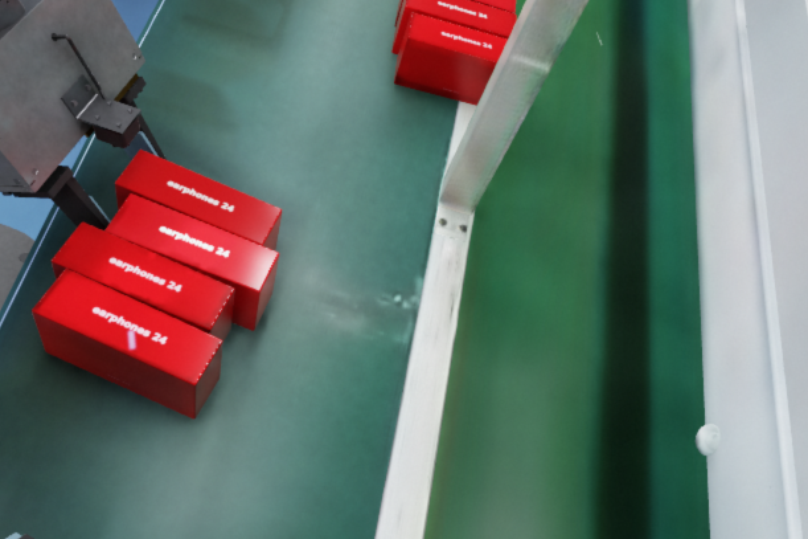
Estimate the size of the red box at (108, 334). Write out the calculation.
Real size ≈ 13.3 cm
Endpoints: (38, 302), (216, 384)
Apparent size = sqrt((216 - 38)^2 + (384 - 302)^2) = 196 px
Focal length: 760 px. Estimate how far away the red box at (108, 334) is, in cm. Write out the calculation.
Depth = focal length * real size / apparent size = 760 * 13.3 / 196 = 51.6 cm
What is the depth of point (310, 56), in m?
0.801
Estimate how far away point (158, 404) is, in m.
0.575
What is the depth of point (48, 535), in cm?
51.1
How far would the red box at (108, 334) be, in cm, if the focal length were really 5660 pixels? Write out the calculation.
Depth = focal length * real size / apparent size = 5660 * 13.3 / 196 = 384.1 cm
